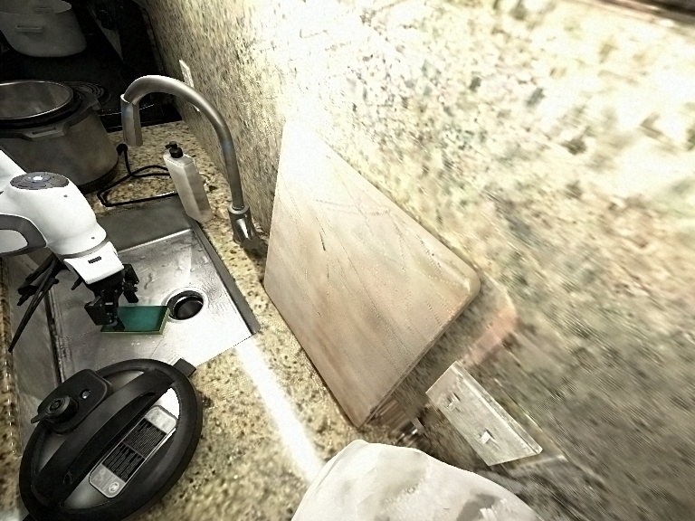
- I'd like the distance from the camera to the wooden cutting board at (x=356, y=297). Use centimetres.
= 41.6
- Between the soap bottle at (x=193, y=207) and the black power cord at (x=124, y=148), which is at greater depth?
= black power cord
- Between the black power cord at (x=124, y=148) and the soap bottle at (x=193, y=207), what's the distance (centimetres)?
= 37.7
